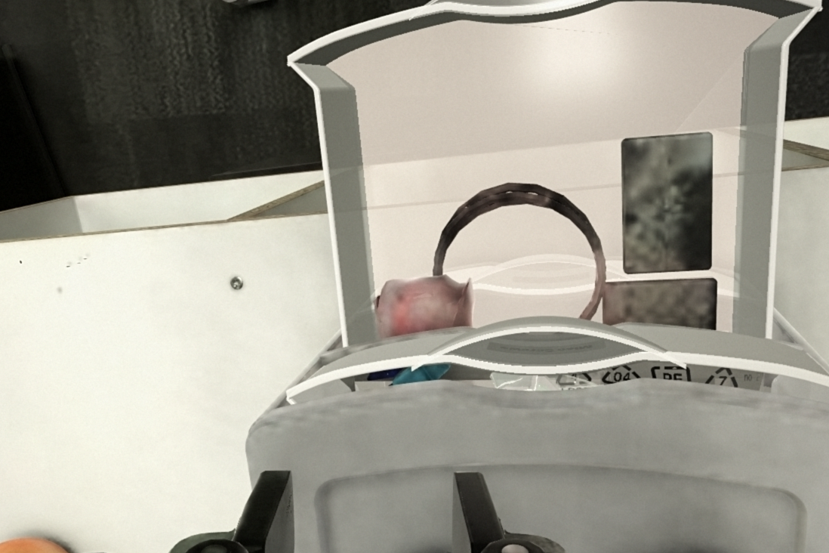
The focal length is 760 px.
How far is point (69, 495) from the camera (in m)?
0.474
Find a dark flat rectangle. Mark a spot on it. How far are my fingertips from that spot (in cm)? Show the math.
Where the fingertips would meet: at (372, 507), depth ≈ 18.0 cm
Dark flat rectangle: at (657, 186), depth ≈ 28.8 cm
Forward = object depth − fingertip depth = 28.8 − 18.0 = 10.8 cm
Right of the fingertips ≈ 10.4 cm
Down from the fingertips ≈ -9.6 cm
Straight-line distance = √(forward² + right² + down²) = √(10.8² + 10.4² + (-9.6)²) = 17.8 cm
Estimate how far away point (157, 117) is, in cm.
122.0
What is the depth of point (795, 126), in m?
0.604
